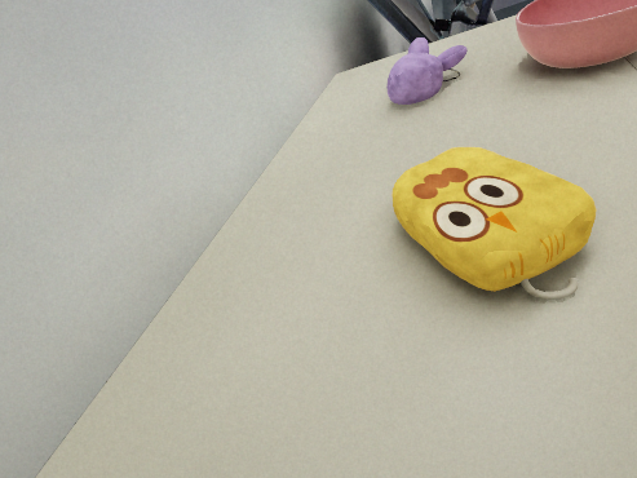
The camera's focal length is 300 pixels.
As the crow flies, the pink bowl at pixel (573,12) to the purple plush toy at pixel (420,76) is 18.2 centimeters.
The actual distance between the spot at (147,1) and the yellow plush toy at pixel (454,216) is close to 34.0 centimeters.
The pink bowl at pixel (573,12) is farther from the camera than the yellow plush toy at pixel (454,216) by 14.2 centimeters.
